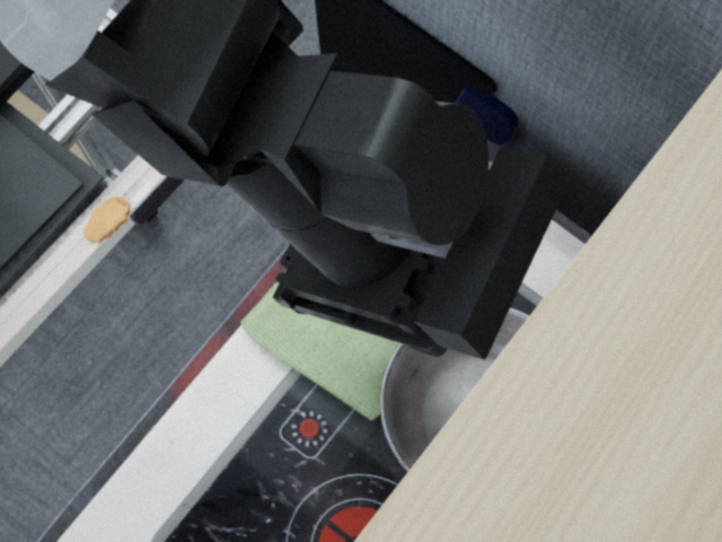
Guess how far pixel (x=156, y=477) is from the lens. Report lengths in mm. about 744 millimeters
What's the z-distance of pixel (x=68, y=331) from the camera? Report lengths in mm. about 1433 millimeters
Depth estimate for pixel (x=662, y=465), please. Report lengths in mm. about 312 millimeters
depth from camera for pixel (x=677, y=16)
Report lengths in mm. about 654 millimeters
